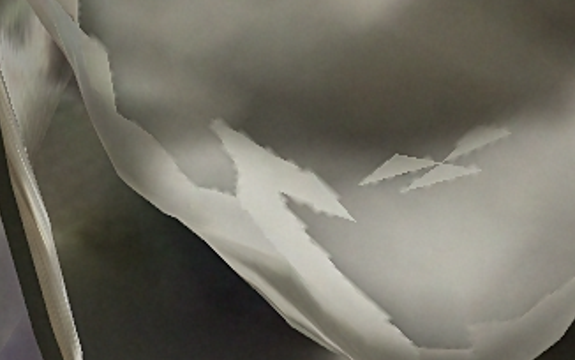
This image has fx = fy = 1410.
Query: What's the range from the camera to the point at column 344, row 60? Use m. Use a full sentence.
Result: Seen from the camera, the point at column 344, row 60 lies at a depth of 0.181 m.
Query: what is distance between the point at column 201, row 177 and the point at column 297, row 244
Use m. Use a full sentence.
Result: Going straight from the point at column 201, row 177 to the point at column 297, row 244 covers 0.017 m.
Query: Measure the point at column 344, row 60 to the point at column 551, row 39, straight line. Use m. Use a full sentence.
Result: The estimated distance from the point at column 551, row 39 to the point at column 344, row 60 is 0.030 m.
Query: At what distance from the camera does the point at column 297, row 244 appear? Use m. Use a full sentence.
Result: From where the picture was taken, the point at column 297, row 244 is about 0.202 m away.
